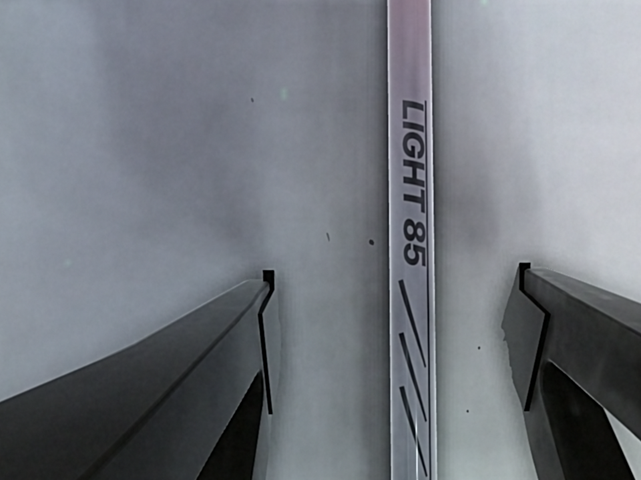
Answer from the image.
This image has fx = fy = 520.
> Calculate the distance from the badminton racket @ (418,253) to the spot at pixel (187,23).
Roughly 6.1 cm.
> Calculate the distance from the spot at pixel (368,243) to the spot at pixel (394,345).
Roughly 2.2 cm.
> Calculate the distance from the spot at pixel (308,227) to the spot at pixel (22,95).
Roughly 5.8 cm.
> Calculate the distance from the spot at pixel (567,101) to the spot at pixel (79,72).
Roughly 9.0 cm.
> Report the depth value at the badminton racket @ (418,253).
Roughly 7.8 cm.
> Say the depth of the spot at pixel (567,101).
Roughly 9.3 cm.
